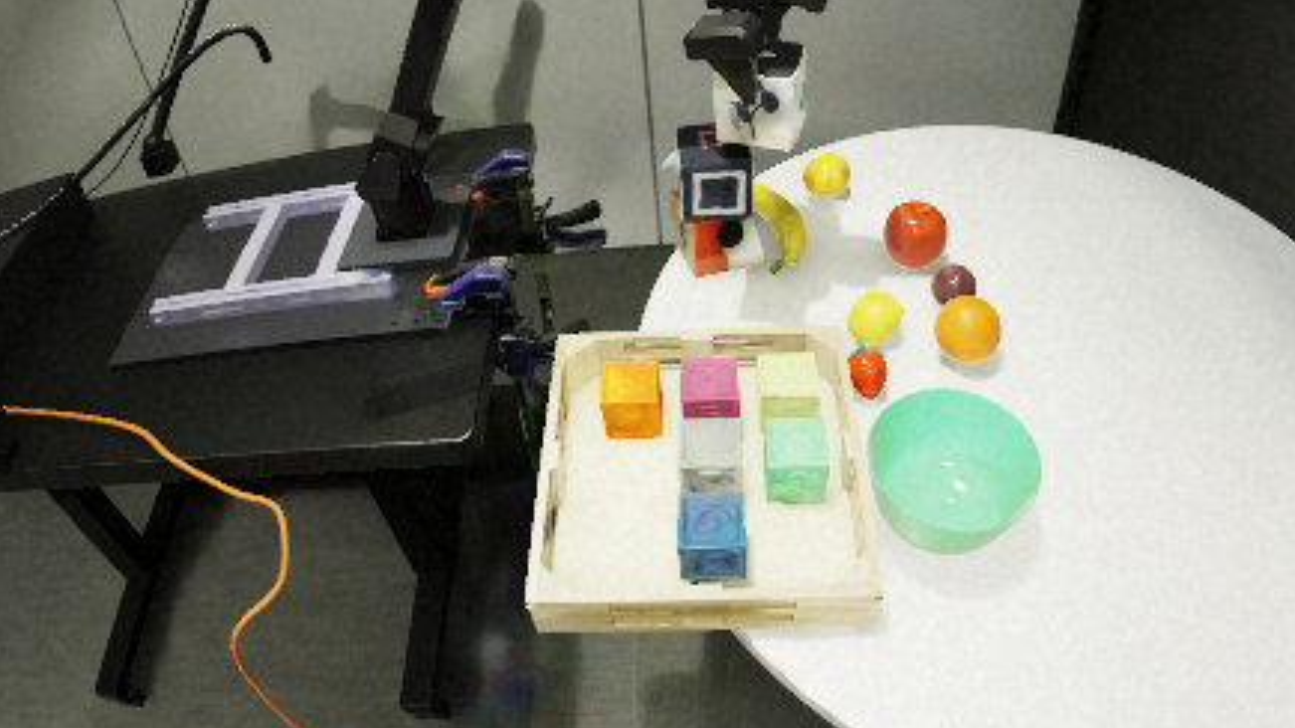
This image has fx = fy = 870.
Prompt: Please identify which of the patterned cube located at (x=717, y=186) and the green block located at (x=810, y=469) is nearest the camera.
Response: the green block

Prompt: Would you say the green bowl located at (x=977, y=484) is wider than 0.1 metres? Return a boolean.
Response: true

Prompt: Range to the grey block located at (x=699, y=443)?
Response: approximately 0.750 metres

Prompt: Depth of the green bowl located at (x=977, y=484) from the viewer?
Response: approximately 0.770 metres

